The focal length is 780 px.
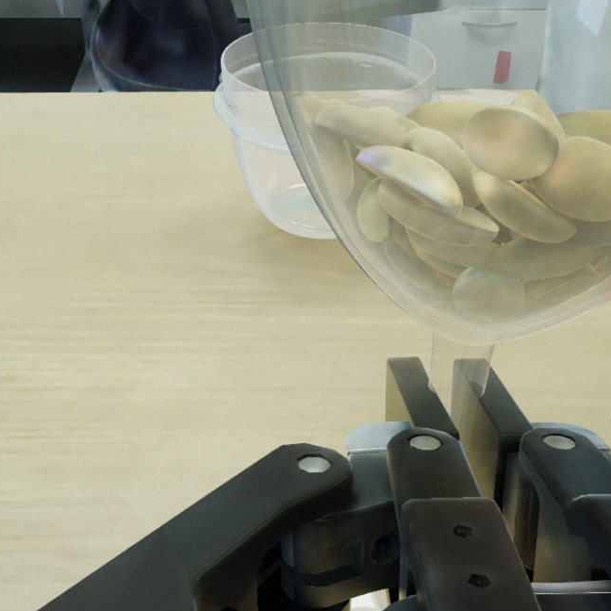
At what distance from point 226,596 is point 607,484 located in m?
0.056

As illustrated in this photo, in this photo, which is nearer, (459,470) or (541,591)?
(541,591)

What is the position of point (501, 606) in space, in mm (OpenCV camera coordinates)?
(20, 31, 81)

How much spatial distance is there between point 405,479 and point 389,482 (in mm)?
10

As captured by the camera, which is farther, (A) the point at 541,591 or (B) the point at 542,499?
(B) the point at 542,499

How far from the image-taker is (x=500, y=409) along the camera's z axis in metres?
0.142

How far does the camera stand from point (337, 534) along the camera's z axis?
0.115 m

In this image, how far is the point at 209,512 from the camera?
4.12 inches

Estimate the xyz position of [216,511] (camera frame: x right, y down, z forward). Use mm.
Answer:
(-12, 28, 105)

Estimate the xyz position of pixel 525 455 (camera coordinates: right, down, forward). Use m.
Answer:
(0.034, 0.024, 0.123)

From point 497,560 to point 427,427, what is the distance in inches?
1.81

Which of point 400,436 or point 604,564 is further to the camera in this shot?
point 400,436

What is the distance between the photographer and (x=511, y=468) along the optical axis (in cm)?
13.0

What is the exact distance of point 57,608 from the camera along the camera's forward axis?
0.087 metres

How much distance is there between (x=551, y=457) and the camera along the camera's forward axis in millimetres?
119

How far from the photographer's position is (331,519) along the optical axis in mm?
114

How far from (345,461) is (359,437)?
0.061 feet

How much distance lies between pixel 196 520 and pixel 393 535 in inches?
1.40

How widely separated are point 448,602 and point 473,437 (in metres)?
0.071

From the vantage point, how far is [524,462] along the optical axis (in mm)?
123

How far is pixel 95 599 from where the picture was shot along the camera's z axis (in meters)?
0.088
